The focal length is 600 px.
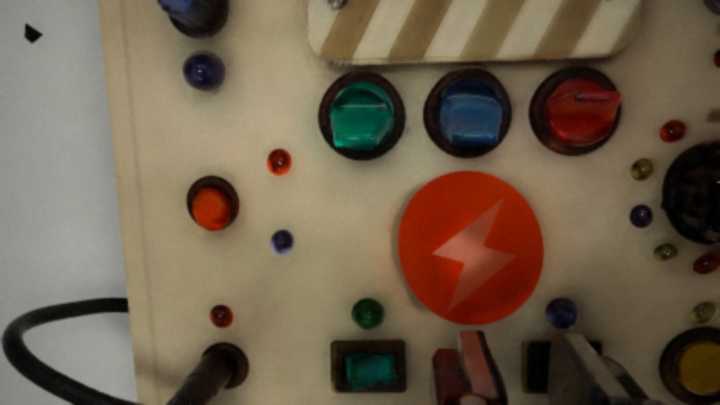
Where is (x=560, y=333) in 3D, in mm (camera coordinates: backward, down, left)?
(-154, 34, -51)

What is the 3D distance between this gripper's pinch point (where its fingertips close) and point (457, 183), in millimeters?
51

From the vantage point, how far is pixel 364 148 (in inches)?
6.24

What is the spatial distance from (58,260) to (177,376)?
66 millimetres

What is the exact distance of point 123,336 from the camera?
0.21m

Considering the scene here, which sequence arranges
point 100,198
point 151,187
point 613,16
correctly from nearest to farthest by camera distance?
1. point 613,16
2. point 151,187
3. point 100,198

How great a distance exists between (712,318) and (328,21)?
0.425ft

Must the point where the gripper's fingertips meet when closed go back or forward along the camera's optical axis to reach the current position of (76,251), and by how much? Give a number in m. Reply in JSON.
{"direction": "forward", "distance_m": 0.045}

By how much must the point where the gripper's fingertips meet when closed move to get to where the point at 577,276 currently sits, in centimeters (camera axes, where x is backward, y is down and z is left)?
(-0.4, -2.4, -1.8)

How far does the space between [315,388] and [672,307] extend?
0.10 meters

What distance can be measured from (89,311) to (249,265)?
0.05m

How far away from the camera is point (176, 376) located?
0.585 ft

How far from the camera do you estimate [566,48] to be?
0.493 feet

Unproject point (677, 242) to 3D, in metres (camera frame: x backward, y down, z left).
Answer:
(-0.162, 0.011, -0.085)

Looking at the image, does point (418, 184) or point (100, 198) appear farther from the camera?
point (100, 198)

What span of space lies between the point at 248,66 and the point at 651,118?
4.19 inches

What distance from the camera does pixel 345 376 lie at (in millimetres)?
174

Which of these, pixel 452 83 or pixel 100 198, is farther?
pixel 100 198

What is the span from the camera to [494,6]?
0.15m

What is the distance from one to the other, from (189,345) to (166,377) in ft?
0.04

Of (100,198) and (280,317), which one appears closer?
(280,317)

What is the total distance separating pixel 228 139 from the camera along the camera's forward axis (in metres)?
0.16

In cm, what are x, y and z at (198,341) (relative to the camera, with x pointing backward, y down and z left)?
(-17.6, 4.0, 4.7)

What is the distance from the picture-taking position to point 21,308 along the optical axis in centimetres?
21.2

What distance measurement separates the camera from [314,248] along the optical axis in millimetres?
168

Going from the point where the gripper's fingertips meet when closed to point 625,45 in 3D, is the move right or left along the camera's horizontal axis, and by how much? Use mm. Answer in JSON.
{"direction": "right", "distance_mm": 25}

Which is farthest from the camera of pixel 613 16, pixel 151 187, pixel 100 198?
pixel 100 198
